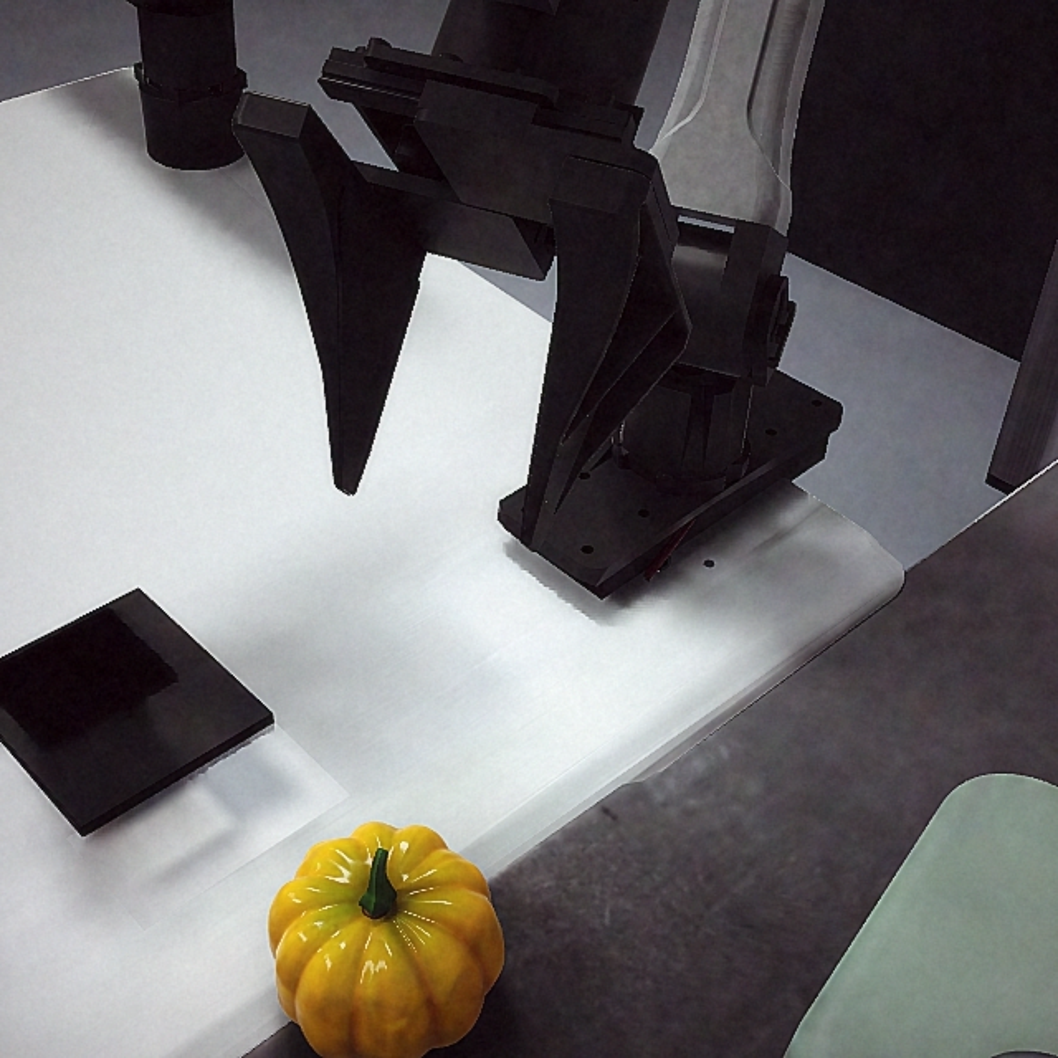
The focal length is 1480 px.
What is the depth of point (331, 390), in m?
0.418
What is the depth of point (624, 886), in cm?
58.4
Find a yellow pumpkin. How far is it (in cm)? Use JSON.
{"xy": [382, 916], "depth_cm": 50.6}
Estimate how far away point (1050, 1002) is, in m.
0.447
